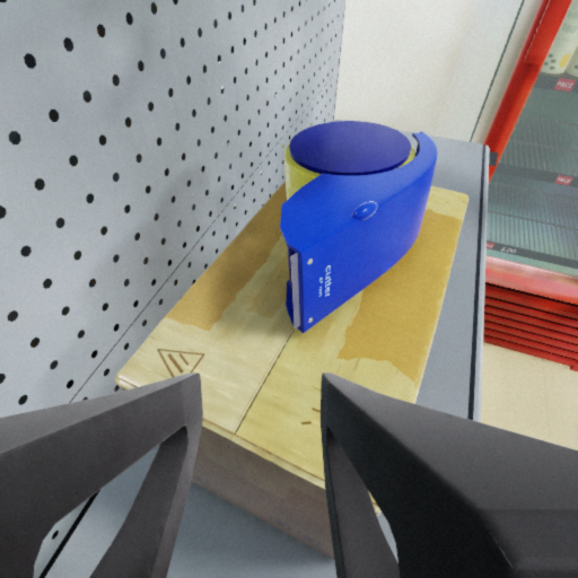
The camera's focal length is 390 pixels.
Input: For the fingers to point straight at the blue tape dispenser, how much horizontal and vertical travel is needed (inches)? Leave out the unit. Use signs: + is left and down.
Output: (-1.4, -1.8)
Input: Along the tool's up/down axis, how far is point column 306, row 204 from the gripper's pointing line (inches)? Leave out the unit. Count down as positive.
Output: -1.6
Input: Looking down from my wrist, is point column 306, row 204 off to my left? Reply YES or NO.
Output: NO.
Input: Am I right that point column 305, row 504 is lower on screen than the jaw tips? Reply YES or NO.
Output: YES.
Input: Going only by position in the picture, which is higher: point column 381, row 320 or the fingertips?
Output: Point column 381, row 320.
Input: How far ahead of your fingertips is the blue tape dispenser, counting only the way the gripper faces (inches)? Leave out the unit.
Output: 5.0
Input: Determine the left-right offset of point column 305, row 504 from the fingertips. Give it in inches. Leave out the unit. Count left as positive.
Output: -0.6
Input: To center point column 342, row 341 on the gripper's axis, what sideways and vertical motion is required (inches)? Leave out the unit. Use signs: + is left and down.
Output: (-1.5, 1.3)
